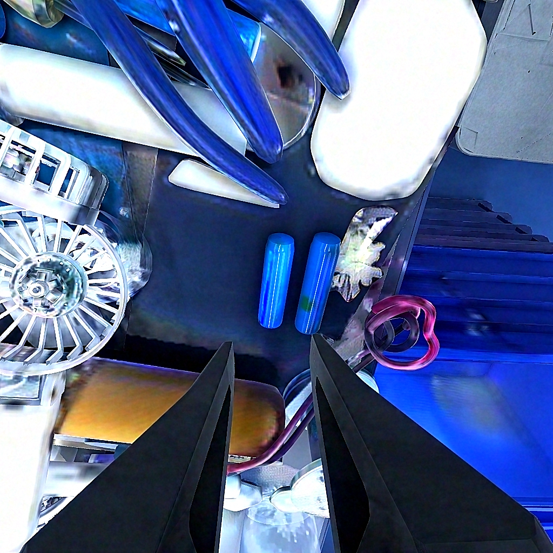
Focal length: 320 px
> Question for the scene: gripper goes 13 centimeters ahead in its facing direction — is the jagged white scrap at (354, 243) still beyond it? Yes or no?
no
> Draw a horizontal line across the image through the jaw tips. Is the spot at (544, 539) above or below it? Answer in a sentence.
The spot at (544, 539) appears below the jaw tips in the image.
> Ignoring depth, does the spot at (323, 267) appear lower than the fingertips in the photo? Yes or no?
No.
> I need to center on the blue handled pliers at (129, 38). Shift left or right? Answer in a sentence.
Pretty sure it's left.
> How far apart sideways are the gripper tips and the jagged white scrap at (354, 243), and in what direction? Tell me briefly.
Close to 4.2 centimeters to the right.
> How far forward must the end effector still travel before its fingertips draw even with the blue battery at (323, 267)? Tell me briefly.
4.4 centimeters ahead.
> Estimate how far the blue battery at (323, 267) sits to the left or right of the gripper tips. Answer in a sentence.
It's 2.6 centimeters to the right.
